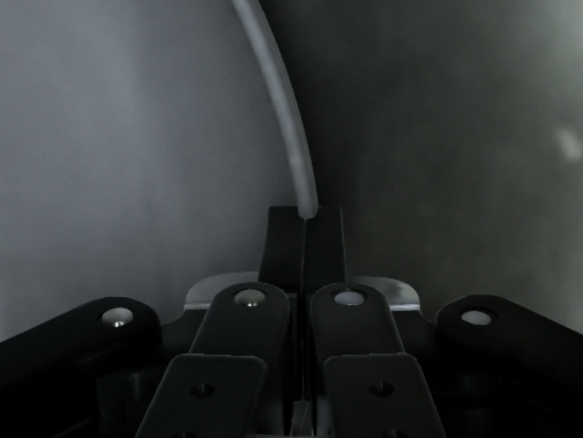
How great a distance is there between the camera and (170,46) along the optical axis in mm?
169

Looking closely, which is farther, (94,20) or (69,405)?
(94,20)

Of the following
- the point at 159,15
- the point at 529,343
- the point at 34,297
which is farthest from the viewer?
the point at 34,297

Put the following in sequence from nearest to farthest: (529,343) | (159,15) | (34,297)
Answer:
(529,343) → (159,15) → (34,297)

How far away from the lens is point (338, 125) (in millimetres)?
177

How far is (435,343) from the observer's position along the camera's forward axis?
12.3 cm

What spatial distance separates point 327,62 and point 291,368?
0.07 metres

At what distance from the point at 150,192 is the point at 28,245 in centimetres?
3.5

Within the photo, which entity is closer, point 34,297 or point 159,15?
point 159,15

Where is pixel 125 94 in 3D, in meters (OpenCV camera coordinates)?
(-0.034, -0.026, 0.178)

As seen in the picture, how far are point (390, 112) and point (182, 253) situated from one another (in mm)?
55

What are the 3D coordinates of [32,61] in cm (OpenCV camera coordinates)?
(-5.4, -3.3, 18.1)

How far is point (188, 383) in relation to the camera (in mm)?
101

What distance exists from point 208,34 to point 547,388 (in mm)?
92

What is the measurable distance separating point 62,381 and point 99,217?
8.1 cm

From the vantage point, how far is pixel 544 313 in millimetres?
181

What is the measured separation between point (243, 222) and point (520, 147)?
5.8 cm

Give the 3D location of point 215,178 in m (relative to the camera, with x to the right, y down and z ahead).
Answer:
(-0.016, -0.008, 0.178)

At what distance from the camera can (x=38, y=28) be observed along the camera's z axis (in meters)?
0.18

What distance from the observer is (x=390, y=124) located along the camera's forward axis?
17.4cm

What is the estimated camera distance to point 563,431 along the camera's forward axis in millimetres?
119

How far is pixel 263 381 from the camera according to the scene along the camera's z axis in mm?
106

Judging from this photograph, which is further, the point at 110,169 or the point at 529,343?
the point at 110,169
